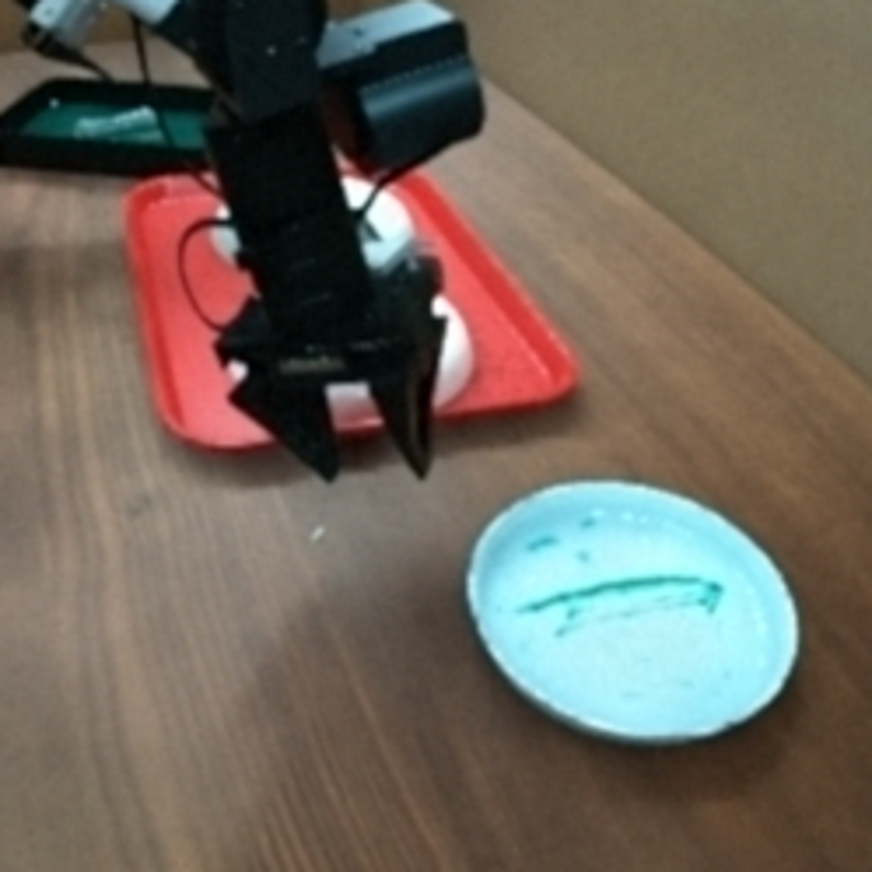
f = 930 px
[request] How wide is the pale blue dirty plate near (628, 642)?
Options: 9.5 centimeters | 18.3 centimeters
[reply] 18.3 centimeters
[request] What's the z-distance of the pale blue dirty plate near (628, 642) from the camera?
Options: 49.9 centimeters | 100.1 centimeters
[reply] 49.9 centimeters
